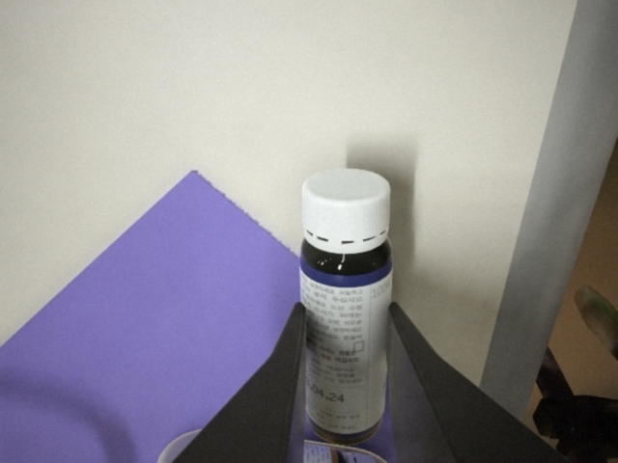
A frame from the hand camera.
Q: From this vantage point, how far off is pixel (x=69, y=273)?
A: 195 millimetres
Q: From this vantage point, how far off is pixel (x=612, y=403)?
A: 335 millimetres
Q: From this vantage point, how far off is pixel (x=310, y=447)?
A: 241 millimetres
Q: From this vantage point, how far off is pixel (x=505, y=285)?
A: 203 millimetres
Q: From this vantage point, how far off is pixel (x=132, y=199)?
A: 178 millimetres
